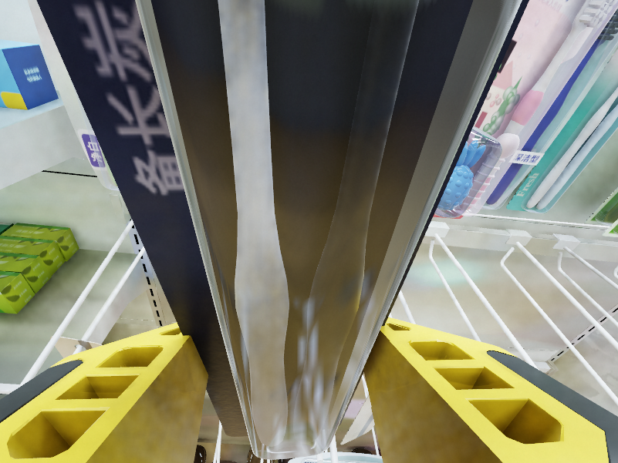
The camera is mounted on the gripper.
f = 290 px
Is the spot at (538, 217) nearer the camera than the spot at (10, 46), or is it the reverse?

spot at (10, 46)

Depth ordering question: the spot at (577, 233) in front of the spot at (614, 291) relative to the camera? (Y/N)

Y

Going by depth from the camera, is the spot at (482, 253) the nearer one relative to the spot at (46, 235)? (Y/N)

N

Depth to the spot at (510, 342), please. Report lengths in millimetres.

633

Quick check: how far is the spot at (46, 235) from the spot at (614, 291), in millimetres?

958

